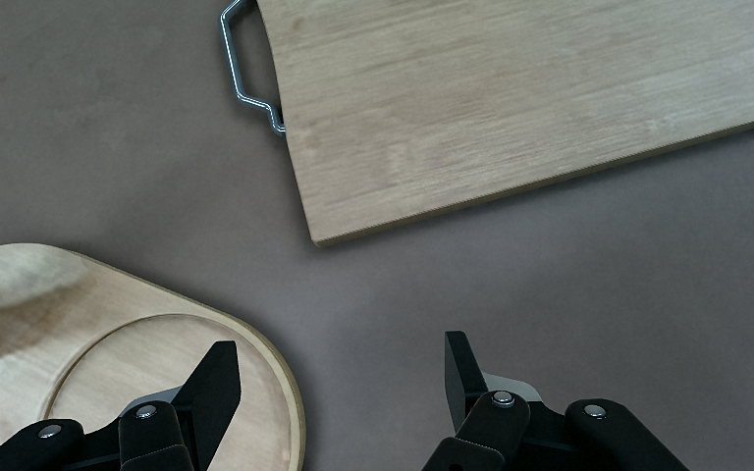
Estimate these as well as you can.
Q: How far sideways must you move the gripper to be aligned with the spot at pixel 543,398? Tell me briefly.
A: Roughly 3.7 inches to the right.
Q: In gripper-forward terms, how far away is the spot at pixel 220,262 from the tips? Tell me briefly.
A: About 4.0 inches.
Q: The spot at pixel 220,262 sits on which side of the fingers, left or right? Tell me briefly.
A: left
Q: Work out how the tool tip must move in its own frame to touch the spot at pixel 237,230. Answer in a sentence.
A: Head 2.6 inches to the left, 0.7 inches up and 4.3 inches forward.
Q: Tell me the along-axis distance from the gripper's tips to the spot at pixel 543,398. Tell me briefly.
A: Estimated 2.7 inches.
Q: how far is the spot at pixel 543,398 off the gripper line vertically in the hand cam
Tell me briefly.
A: Just 2.3 inches down.
